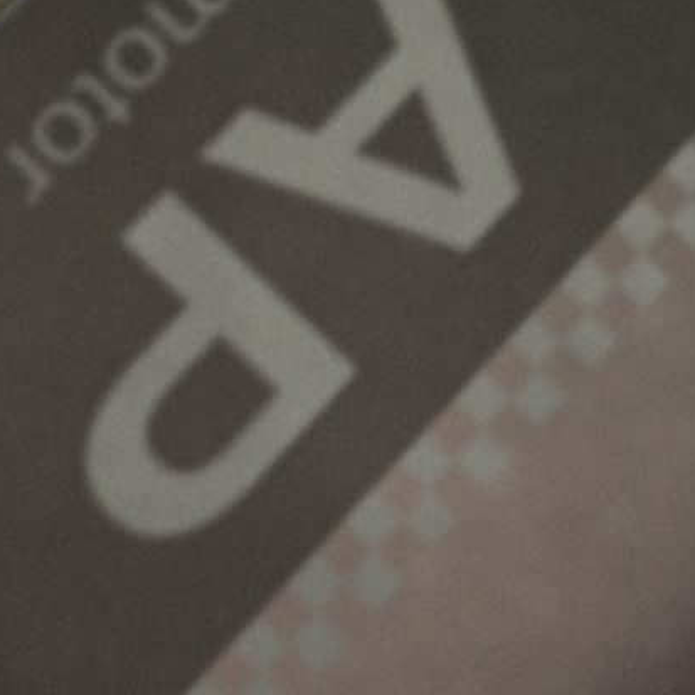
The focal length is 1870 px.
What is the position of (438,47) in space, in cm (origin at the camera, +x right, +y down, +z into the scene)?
(0.4, -1.3, 8.3)

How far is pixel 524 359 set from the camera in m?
0.084

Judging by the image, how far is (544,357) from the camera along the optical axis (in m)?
0.084

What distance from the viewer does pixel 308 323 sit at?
8.2cm

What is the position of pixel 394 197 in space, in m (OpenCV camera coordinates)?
(0.002, -0.007, 0.083)

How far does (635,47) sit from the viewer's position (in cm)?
8.5

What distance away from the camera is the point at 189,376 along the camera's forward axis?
3.19 inches

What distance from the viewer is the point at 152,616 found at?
0.080 m

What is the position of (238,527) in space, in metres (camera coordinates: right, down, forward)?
(-0.005, 0.008, 0.081)

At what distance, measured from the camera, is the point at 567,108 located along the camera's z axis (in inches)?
3.33

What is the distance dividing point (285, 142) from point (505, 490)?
18 millimetres

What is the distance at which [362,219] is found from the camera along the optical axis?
0.083 metres

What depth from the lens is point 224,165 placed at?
81mm
